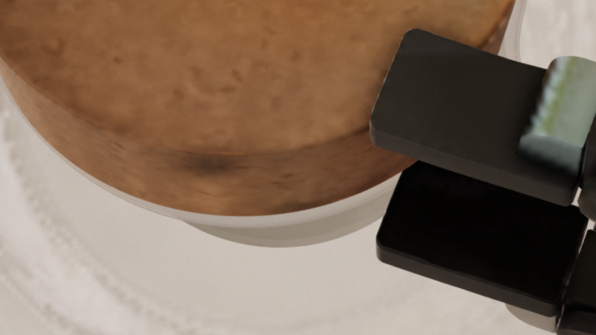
Q1. what's the gap in depth from the spot at pixel 281,99 to the spot at pixel 23,161
[1] 61.6 in
[2] 9.8 in
[3] 18.0 in
[4] 33.3 in
A1. [2] 9.8 in

Q2. the depth at the spot at pixel 512,204?
[1] 8.8 in
[2] 4.8 in
[3] 16.2 in
A2. [3] 16.2 in

Q3. Please determine how far apart the spot at pixel 437,3 and the spot at pixel 512,204 are.
[1] 0.9 in
[2] 1.8 in
[3] 7.7 in
[4] 3.7 in
A3. [2] 1.8 in

Q4. Depth estimate for the spot at pixel 437,3, please.
[1] 22.1 in
[2] 31.8 in
[3] 45.7 in
[4] 15.4 in
A4. [4] 15.4 in

Q5. Which lies at the greater depth: the spot at pixel 595,256 or the spot at pixel 189,247?
[1] the spot at pixel 189,247
[2] the spot at pixel 595,256
A5. [1] the spot at pixel 189,247

